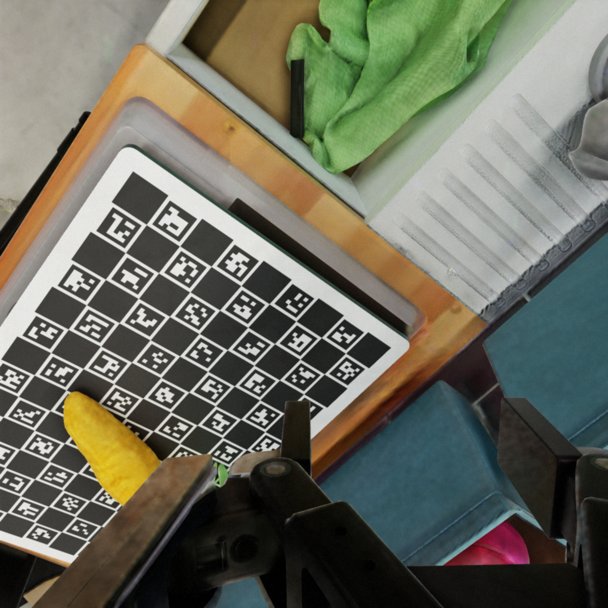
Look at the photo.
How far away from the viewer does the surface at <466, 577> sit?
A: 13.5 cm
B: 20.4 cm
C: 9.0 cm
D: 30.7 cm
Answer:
C
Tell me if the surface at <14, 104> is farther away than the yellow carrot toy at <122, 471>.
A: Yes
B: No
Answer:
A
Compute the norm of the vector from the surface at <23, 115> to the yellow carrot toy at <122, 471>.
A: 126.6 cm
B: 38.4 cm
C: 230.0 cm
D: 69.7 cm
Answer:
D
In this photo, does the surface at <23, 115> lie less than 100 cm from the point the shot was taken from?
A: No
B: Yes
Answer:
B
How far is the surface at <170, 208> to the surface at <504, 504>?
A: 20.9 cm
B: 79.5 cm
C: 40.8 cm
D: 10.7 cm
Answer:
A
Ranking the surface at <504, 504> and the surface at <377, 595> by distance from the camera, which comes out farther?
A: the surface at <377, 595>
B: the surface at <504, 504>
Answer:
B
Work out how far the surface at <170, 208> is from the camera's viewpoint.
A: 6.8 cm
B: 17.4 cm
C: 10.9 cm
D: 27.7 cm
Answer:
D
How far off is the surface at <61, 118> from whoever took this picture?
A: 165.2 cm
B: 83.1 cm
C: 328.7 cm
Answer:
B
